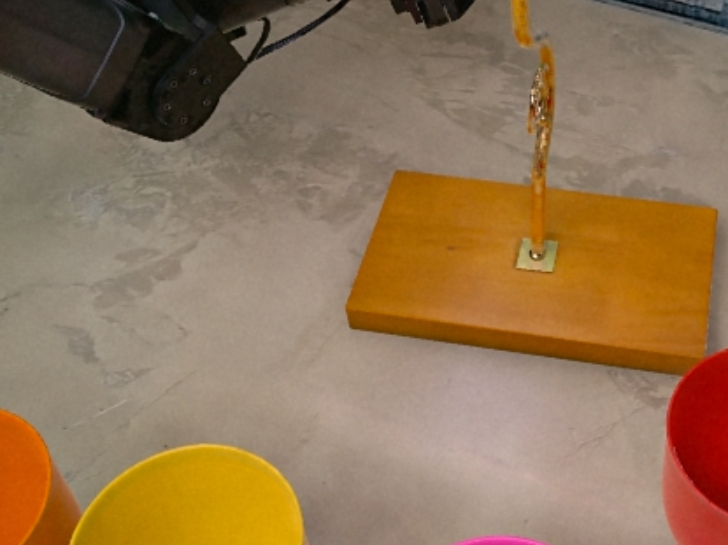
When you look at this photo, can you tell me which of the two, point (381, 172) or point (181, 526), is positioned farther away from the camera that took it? point (381, 172)
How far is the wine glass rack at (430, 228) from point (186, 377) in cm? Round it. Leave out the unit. 17
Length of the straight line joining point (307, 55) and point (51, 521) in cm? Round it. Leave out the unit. 50
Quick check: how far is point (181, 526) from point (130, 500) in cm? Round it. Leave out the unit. 4
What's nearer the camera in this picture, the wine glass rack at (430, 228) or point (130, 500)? point (130, 500)
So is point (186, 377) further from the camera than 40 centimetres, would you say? Yes.
